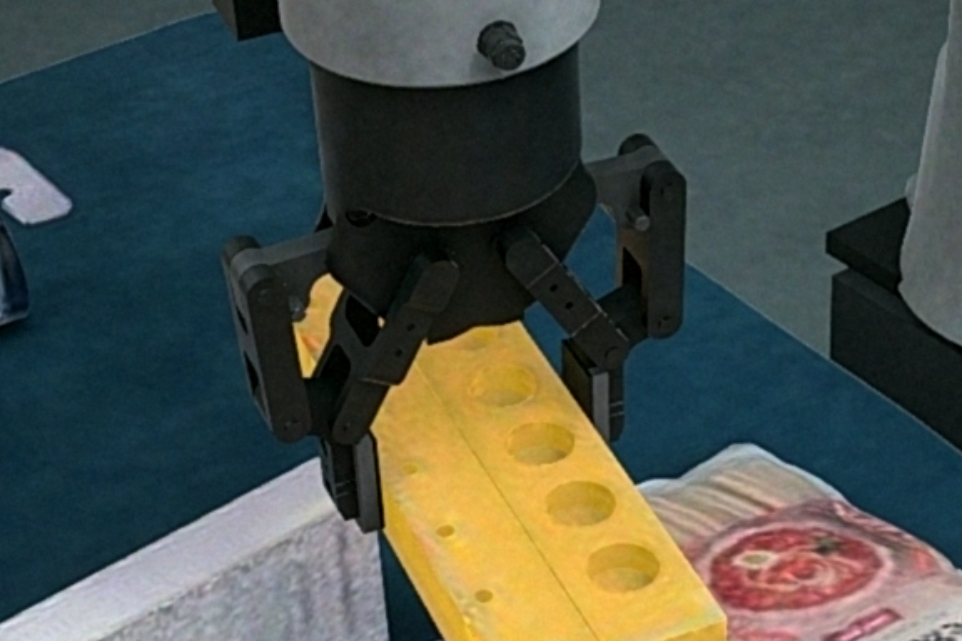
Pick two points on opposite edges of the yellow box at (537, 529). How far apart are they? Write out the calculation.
Actual size ≈ 7.3 cm
Opposite edges: (420, 596), (629, 478)
Apparent size = sqrt((629 - 420)^2 + (596 - 478)^2) = 240 px
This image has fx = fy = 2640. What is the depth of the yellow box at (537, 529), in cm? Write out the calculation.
Distance from the camera = focal length * actual size / apparent size = 2640 * 7.3 / 240 = 80.3 cm
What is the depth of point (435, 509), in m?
0.79
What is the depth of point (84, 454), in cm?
103.5
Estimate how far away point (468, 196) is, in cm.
72.1
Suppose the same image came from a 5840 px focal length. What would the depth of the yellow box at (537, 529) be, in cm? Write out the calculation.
Distance from the camera = focal length * actual size / apparent size = 5840 * 7.3 / 240 = 177.6 cm
